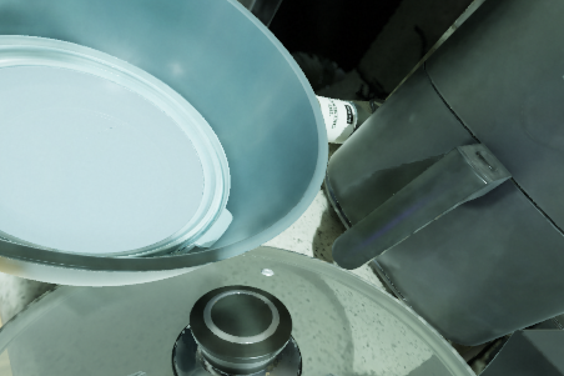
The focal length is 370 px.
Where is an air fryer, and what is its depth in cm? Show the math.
Position in the image: (488, 254)
Edge pixels: (353, 134), (537, 322)
Span in pixels = sqrt((537 - 353)^2 + (322 - 134)^2) = 263 px
True span ≈ 23.4 cm
Distance from the camera = focal length * true span / span in pixels = 370 * 23.4 / 263 = 32.9 cm
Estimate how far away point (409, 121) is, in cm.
33.7
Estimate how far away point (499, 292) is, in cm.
30.8
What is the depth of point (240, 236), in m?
0.24
